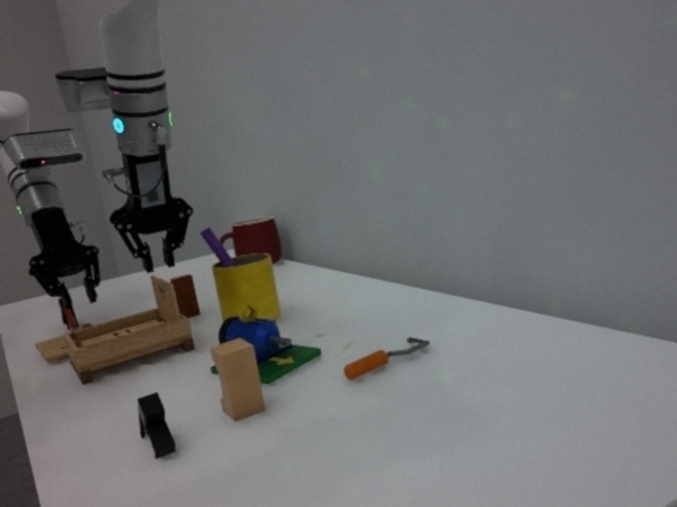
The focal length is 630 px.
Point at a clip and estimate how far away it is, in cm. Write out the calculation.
Pixel: (148, 405)
Opposite edges: (144, 396), (163, 456)
Size in pixels = √((163 − 144)² + (456 − 396)²) = 63 px
Physical size ≈ 4.8 cm
Depth = focal length × physical size ÷ size in pixels = 630 × 4.8 ÷ 63 = 48.0 cm
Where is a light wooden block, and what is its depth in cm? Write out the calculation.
Pixel: (242, 362)
Opposite edges: (230, 340), (245, 417)
Size in pixels = √((245 − 230)² + (417 − 340)²) = 78 px
Physical size ≈ 6.5 cm
Depth = focal length × physical size ÷ size in pixels = 630 × 6.5 ÷ 78 = 52.5 cm
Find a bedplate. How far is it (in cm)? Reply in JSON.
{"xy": [298, 354], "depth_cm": 63.5}
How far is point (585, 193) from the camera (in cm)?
58.8
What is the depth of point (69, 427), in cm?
56.7
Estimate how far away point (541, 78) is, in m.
0.600
